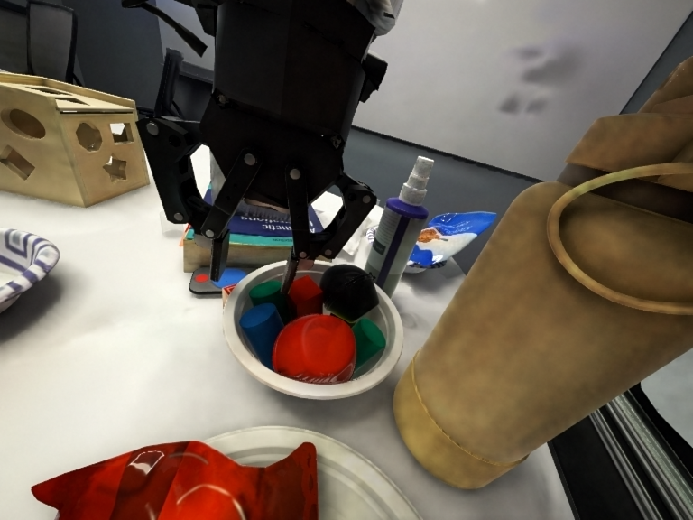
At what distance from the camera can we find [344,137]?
137 millimetres

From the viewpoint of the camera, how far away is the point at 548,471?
0.199 metres

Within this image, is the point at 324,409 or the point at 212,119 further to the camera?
the point at 324,409

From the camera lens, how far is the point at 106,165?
44.4 centimetres

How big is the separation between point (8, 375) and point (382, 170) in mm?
1733

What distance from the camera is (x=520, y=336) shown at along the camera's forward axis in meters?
0.114

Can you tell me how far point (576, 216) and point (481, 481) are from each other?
0.602 ft

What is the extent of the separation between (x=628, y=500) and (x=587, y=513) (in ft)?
0.158

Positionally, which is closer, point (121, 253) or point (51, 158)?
point (121, 253)

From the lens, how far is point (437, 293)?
1.268 ft

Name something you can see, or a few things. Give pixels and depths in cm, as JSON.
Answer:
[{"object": "spray bottle", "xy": [392, 222], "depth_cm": 26.1}]

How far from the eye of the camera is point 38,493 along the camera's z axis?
10.6cm

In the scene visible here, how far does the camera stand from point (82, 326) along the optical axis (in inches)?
8.21

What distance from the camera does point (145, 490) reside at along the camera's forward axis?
0.111 metres

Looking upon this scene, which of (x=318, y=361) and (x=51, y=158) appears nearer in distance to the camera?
(x=318, y=361)

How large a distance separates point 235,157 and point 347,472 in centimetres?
20.6

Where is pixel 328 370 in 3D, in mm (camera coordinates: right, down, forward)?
(-11, 70, 150)

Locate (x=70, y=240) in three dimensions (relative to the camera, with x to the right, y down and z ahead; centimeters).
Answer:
(-34.0, -2.4, 29.2)
